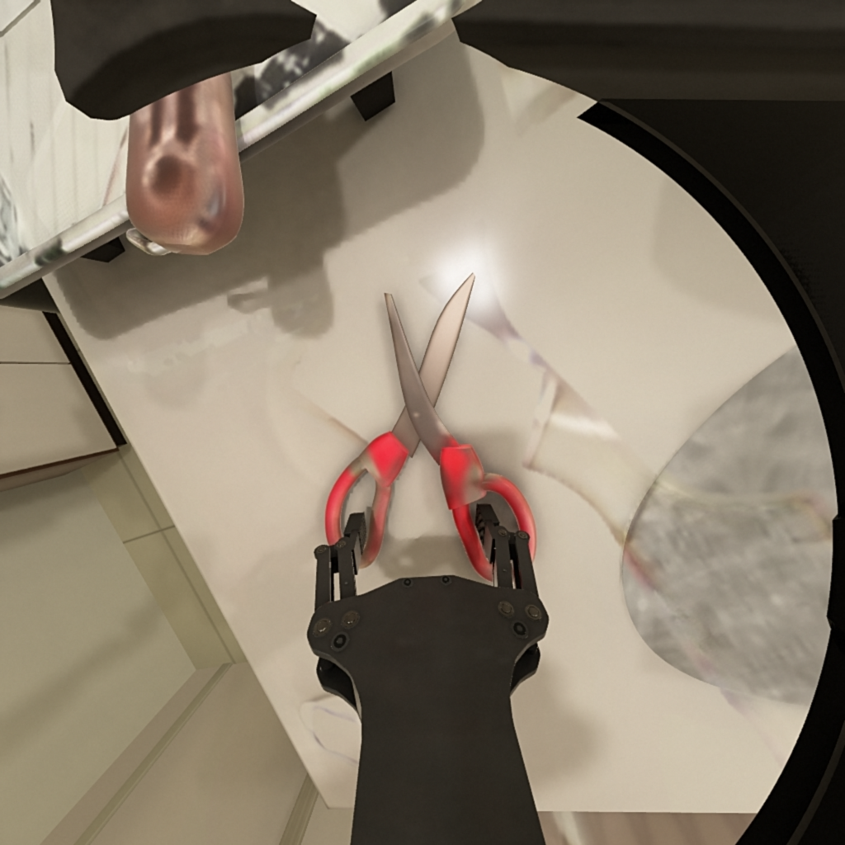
Which of the two, pixel <50, 141> or pixel <342, 19>, is closer to the fingers of the gripper? Answer in a sentence. -> Pixel <342, 19> is the closer one.
In the wrist camera image, what side-to-side and up-down translation aligns the tool tip with pixel <399, 467> in m? Tell me briefly. -> Approximately 0.01 m to the left and 0.03 m up.
How much does the wrist need to advance for the fingertips to be even with pixel <399, 467> in m? Tell me briefly. -> Still 0.01 m.
